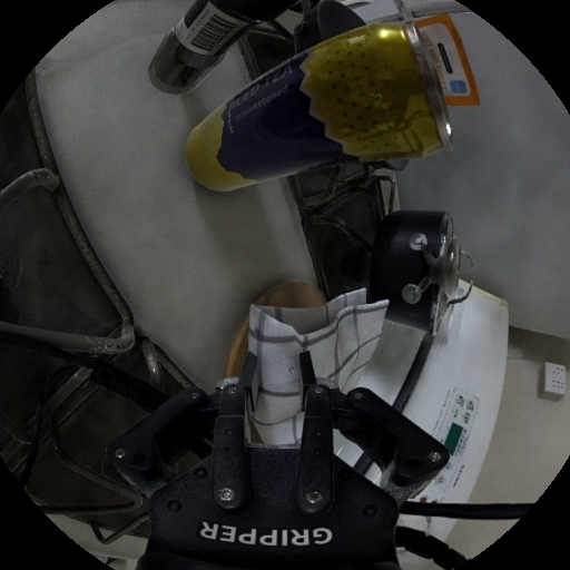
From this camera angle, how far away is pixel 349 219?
0.319 metres

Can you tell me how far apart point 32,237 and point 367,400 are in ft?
0.695

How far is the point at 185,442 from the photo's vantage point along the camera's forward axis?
0.087 m

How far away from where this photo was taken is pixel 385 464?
0.072 metres

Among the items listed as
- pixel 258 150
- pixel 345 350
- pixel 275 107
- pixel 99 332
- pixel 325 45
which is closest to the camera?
pixel 325 45

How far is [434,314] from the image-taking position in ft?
0.690

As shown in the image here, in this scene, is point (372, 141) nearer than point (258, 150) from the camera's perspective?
Yes

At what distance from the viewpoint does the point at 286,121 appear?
69mm

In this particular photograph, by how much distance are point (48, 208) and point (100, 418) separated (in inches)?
6.11

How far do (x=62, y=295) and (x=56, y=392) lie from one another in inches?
2.57

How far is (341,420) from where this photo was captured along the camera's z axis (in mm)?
95

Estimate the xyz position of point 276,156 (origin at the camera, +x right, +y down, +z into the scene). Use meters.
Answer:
(-0.004, -0.055, 0.088)

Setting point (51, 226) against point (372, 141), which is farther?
point (51, 226)

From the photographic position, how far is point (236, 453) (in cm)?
6.2

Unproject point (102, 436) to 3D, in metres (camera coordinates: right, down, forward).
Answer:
(-0.151, 0.126, 0.116)

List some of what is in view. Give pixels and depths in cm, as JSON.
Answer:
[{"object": "small glass spice jar", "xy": [179, 66], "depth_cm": 7.8}, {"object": "grate", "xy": [86, 387], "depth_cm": 9.9}, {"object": "black pot", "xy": [397, 259], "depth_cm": 22.9}]

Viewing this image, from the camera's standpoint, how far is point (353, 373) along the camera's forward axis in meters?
0.226

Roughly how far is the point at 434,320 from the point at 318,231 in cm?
17.2
